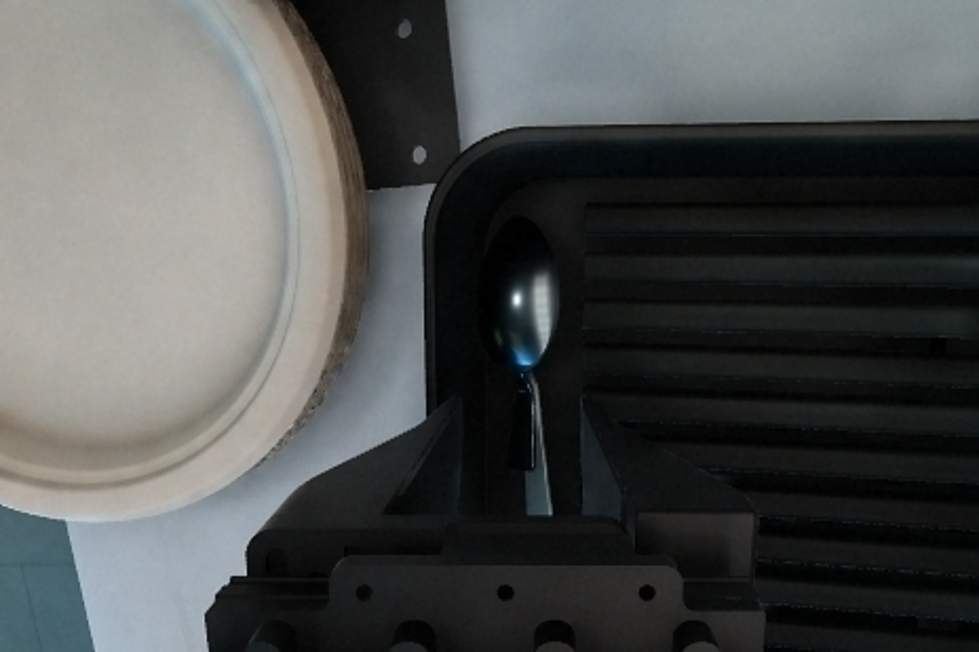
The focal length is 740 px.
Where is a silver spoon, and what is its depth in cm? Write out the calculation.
Location: (515, 304)
Endpoints: (517, 215), (517, 468)
Size in the image = 468 - 215 = 253 px
Physical size ~ 8.2 cm
Distance from the camera = focal length * physical size / size in the image = 740 * 8.2 / 253 = 24.0 cm
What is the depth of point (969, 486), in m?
0.231
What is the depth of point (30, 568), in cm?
138.9
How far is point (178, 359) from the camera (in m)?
0.264
